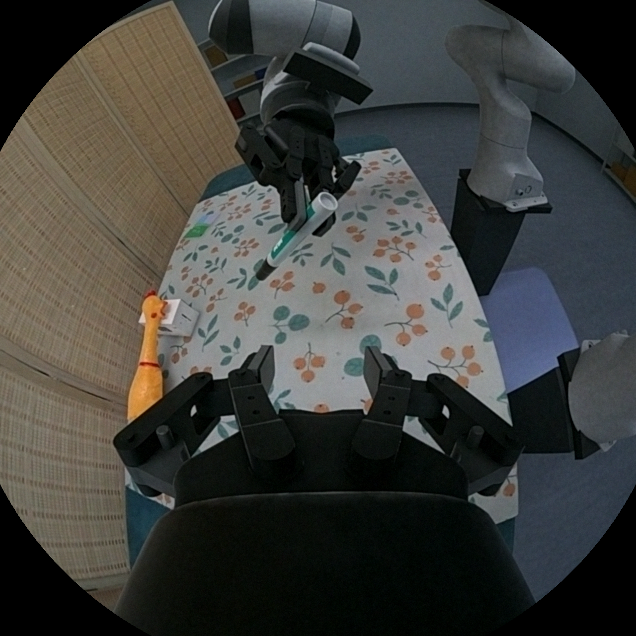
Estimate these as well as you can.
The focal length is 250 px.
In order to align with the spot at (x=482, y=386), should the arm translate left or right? Right
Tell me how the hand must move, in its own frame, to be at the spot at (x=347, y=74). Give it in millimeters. Right 28 mm, then up 253 mm, then forward 68 mm
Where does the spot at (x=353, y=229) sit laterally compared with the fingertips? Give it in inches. Right 3 in
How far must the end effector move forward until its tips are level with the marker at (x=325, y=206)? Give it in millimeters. Approx. 31 mm
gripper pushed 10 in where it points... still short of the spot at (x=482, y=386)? Nope
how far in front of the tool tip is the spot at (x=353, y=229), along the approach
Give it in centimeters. Approx. 37 cm
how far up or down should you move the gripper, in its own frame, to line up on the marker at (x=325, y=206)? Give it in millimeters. Up 99 mm
